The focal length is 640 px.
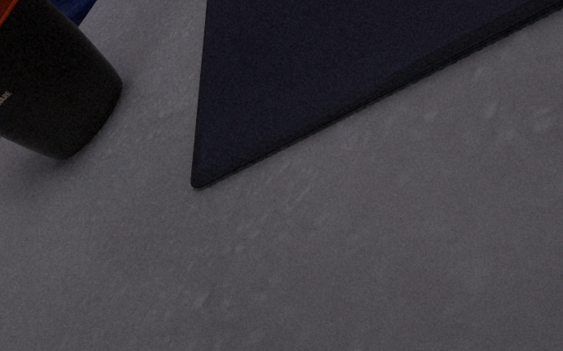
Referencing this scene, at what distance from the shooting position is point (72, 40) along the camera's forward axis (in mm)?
371

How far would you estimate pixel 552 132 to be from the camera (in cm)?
16.9

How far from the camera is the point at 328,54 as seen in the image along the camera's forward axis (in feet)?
0.82

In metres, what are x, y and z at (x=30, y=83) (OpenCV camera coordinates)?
(-0.143, -0.052, 0.351)

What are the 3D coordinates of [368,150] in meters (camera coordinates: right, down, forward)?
(0.028, -0.008, 0.213)

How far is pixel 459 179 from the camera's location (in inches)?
7.11

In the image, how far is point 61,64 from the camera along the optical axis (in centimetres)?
36.1

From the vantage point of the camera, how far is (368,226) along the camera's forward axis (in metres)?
0.19

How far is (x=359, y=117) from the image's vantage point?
22.6cm

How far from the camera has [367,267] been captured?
0.18 m

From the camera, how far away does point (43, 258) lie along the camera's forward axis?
0.34 m

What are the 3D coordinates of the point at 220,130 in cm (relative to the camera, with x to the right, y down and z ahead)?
(-2.7, -2.0, 27.4)

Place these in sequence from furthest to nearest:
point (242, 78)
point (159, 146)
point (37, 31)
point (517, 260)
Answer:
1. point (37, 31)
2. point (159, 146)
3. point (242, 78)
4. point (517, 260)

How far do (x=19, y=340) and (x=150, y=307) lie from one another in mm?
100

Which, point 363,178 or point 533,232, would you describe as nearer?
point 533,232

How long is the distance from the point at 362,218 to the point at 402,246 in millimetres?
20

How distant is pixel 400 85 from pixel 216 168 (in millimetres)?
86

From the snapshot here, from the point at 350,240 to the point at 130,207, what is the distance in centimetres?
14.3

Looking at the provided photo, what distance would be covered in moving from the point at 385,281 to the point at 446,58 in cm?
7.8

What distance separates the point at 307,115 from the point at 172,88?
5.23 inches

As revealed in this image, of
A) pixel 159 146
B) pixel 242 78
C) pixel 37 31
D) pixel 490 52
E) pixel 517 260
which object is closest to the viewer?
pixel 517 260

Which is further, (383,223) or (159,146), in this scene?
(159,146)

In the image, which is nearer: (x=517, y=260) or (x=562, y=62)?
(x=517, y=260)
